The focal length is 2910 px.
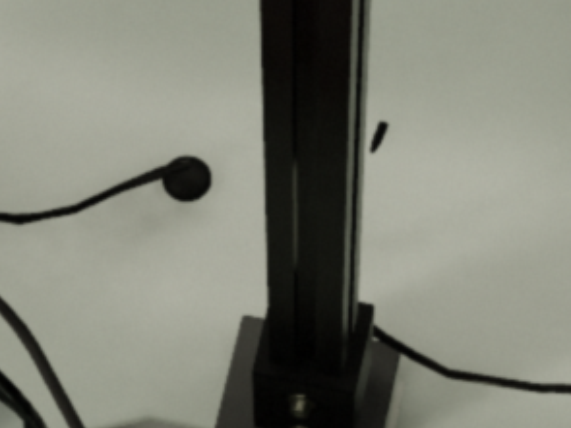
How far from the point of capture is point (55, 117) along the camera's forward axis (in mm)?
1315

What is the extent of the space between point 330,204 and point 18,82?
1.047 ft

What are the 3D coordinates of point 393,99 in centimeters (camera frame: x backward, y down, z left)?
(-131.8, -5.2, -4.9)

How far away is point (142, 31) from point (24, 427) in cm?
48.0

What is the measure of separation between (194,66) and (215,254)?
0.312 ft

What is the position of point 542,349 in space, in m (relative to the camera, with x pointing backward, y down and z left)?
(-1.264, 0.059, -0.112)

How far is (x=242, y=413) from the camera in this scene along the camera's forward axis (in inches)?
48.88

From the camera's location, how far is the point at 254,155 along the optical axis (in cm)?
130.6

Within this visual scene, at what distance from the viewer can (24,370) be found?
126.1 centimetres

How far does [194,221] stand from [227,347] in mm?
63

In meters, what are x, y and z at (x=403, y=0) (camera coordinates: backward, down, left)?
(-1.340, -0.098, -0.055)

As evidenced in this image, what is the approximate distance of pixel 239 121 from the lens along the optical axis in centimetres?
131.3

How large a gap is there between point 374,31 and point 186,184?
11.7cm

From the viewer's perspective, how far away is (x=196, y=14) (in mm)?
1337

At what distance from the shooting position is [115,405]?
1.254 meters

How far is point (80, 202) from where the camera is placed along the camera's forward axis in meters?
1.255

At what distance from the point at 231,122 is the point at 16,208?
0.105 metres

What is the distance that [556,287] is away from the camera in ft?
4.189
